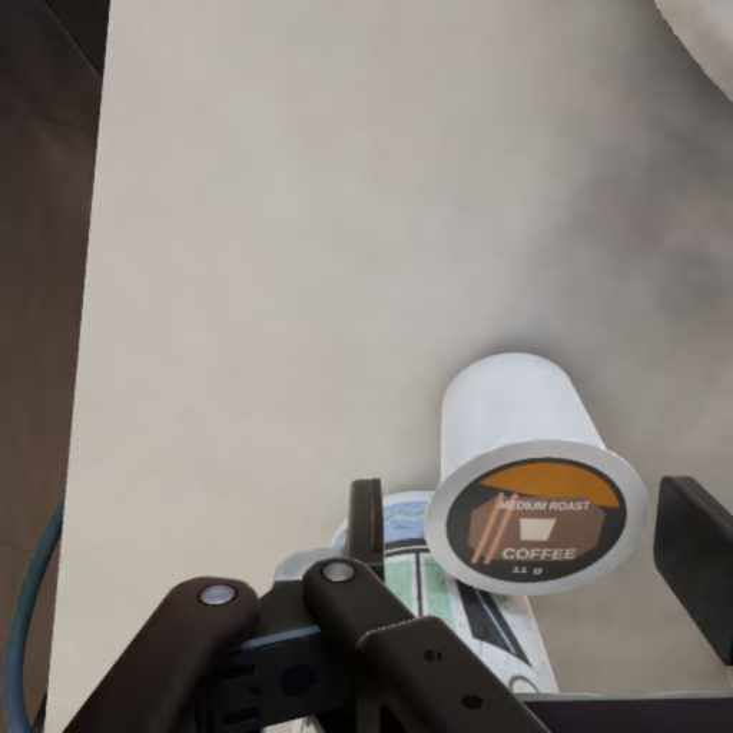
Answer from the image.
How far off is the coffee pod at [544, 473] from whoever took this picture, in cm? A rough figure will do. 16cm
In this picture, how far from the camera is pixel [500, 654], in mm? 178mm
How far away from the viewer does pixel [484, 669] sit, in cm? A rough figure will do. 9cm
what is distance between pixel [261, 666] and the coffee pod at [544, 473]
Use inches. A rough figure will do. 3in
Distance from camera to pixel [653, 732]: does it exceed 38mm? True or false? true
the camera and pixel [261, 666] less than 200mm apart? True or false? true
